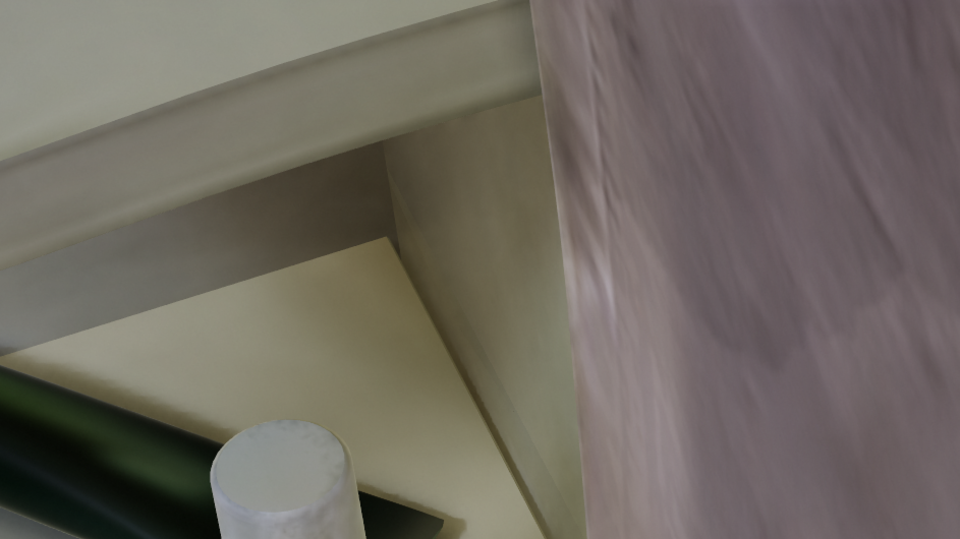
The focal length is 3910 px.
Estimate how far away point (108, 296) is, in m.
0.537
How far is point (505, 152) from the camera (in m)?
0.456
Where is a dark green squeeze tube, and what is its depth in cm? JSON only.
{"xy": [143, 515], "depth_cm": 49.8}
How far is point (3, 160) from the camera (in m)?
0.367
